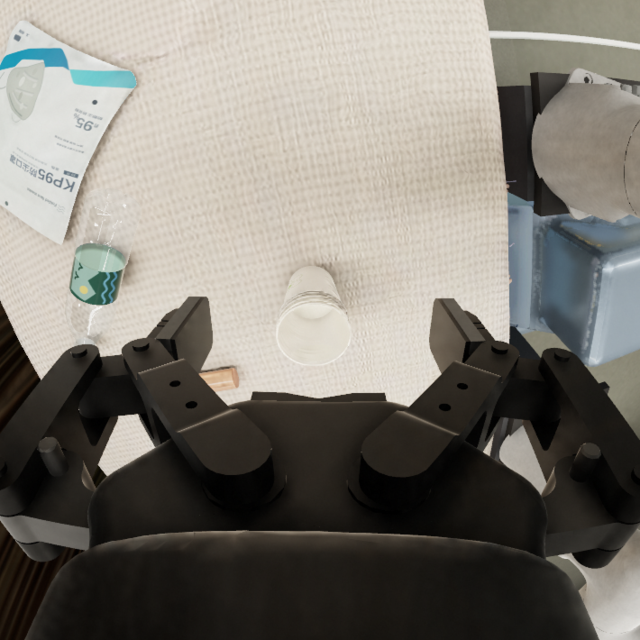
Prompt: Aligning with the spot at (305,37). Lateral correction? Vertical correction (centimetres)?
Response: left: 1.9 / up: 17.7

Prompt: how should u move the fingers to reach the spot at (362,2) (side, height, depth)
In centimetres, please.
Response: right: 4.0 / up: 21.8 / forward: 26.8

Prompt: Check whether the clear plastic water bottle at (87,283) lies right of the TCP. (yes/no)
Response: No

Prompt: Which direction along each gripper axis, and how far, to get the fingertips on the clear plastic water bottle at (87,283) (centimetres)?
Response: left: 25.5 / down: 6.7 / forward: 21.0

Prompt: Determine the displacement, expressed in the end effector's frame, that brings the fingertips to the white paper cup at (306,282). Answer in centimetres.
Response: left: 1.7 / down: 7.2 / forward: 23.2

